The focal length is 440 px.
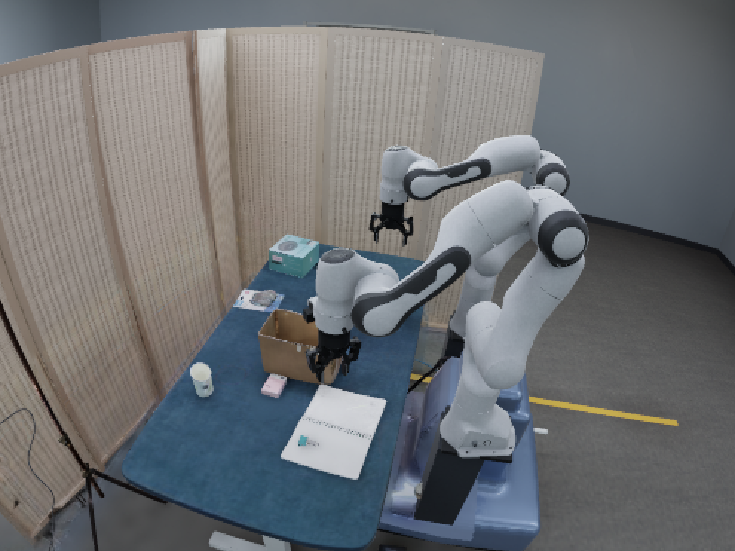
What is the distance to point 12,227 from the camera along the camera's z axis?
1.081 m

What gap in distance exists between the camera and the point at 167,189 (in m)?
1.701

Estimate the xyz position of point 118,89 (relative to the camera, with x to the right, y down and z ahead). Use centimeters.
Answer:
(-89.9, -69.0, 134.4)

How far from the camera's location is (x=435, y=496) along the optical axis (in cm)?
127.2

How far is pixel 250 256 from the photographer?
266.3 centimetres

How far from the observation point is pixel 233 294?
99.23 inches

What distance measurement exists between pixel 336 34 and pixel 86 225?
1.370m

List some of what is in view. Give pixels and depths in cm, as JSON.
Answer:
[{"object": "blister pack", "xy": [273, 300], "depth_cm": 165.0}, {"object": "teal product box", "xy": [285, 256], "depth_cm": 180.0}, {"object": "white open spiral notebook", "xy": [346, 419], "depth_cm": 120.6}]

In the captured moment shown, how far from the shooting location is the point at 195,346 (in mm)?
2135

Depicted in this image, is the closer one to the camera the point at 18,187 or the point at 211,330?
the point at 18,187

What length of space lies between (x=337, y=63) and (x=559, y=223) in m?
1.581

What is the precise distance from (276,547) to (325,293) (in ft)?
3.413

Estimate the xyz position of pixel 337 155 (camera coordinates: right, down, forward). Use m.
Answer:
(-0.149, -0.612, 2.197)

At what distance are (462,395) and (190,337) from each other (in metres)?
1.518

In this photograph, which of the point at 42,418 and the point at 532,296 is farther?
the point at 42,418

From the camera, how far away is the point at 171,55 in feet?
4.845

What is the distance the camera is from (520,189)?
2.622 ft

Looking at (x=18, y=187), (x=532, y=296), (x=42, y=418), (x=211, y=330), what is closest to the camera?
(x=532, y=296)
